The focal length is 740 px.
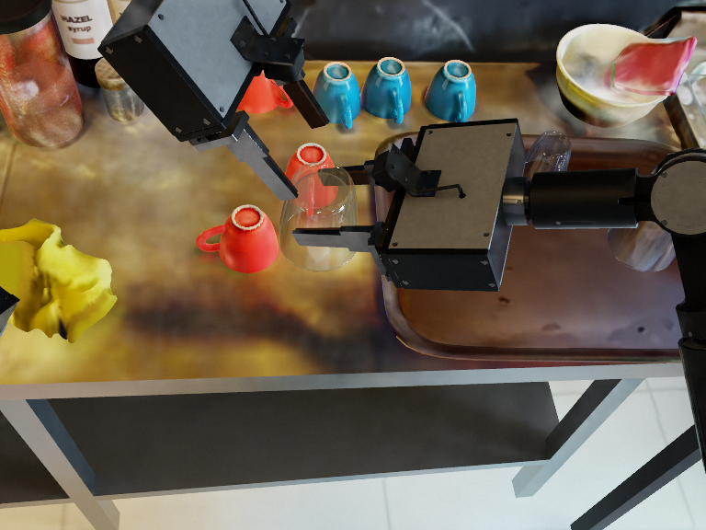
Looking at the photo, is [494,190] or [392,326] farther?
[392,326]

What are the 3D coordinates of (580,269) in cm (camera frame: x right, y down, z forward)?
(25.4, 0.5, 82.3)

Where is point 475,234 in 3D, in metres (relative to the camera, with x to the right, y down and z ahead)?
(0.088, -0.022, 0.531)

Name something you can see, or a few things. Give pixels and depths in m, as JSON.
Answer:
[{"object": "blue cup", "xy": [386, 99], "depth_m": 0.913}, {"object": "red cup", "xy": [244, 244], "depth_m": 0.759}, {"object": "cream bowl", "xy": [583, 49], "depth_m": 0.985}]

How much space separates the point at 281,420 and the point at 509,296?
0.597 meters

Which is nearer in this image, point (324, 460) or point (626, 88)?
point (626, 88)

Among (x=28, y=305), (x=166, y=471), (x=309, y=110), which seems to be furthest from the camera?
(x=166, y=471)

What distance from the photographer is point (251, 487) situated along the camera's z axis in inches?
47.75

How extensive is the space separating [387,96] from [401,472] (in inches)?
25.35

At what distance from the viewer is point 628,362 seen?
2.444ft

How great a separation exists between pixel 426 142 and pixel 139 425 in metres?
0.838

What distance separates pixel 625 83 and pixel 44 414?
0.850 metres

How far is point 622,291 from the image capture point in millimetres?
811

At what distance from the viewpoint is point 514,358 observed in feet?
2.408

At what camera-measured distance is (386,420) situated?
1.277 m

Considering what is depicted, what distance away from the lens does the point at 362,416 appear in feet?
4.193

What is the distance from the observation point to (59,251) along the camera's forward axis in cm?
73.9

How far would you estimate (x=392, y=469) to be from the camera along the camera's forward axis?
1.230m
